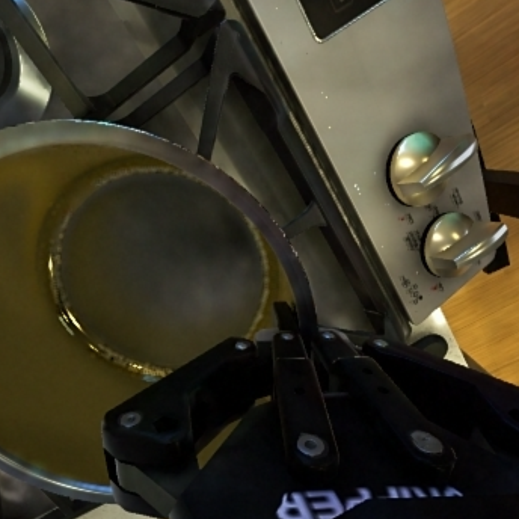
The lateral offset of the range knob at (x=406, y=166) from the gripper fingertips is 10.1cm right.
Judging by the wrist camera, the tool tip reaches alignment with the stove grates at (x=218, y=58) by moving up.
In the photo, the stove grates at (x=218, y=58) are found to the left of the gripper.
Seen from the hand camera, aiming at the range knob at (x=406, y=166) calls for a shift up.
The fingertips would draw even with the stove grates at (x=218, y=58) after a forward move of 8.3cm.
